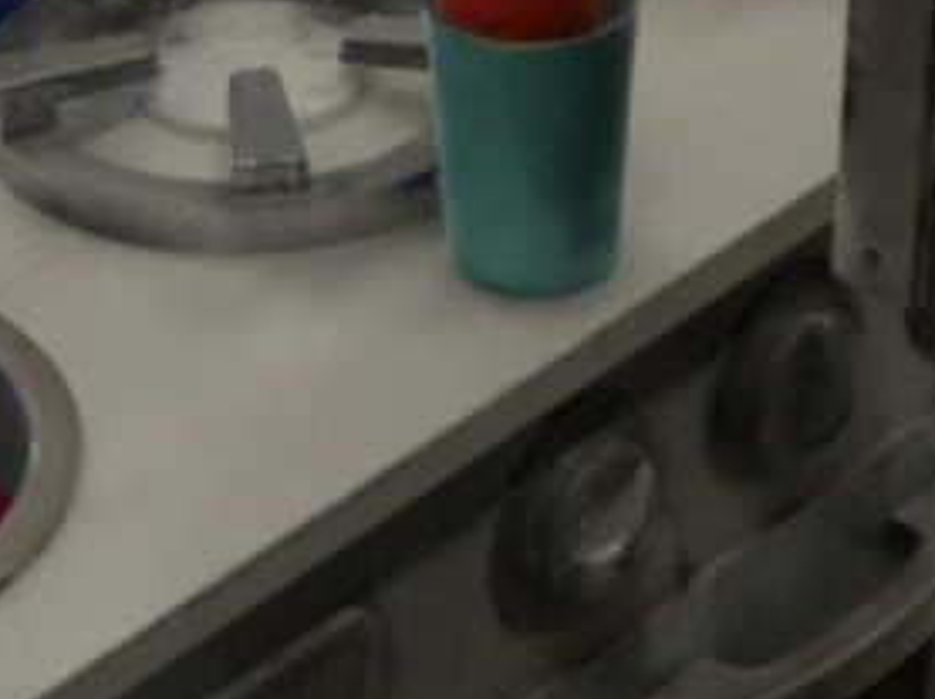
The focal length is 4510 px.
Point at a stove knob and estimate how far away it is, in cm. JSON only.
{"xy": [791, 383], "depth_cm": 104.2}
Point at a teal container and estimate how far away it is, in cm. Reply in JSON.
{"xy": [541, 130], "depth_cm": 96.4}
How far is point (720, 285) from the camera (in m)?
1.011
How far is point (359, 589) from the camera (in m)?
0.955
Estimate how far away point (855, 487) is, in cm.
109.4
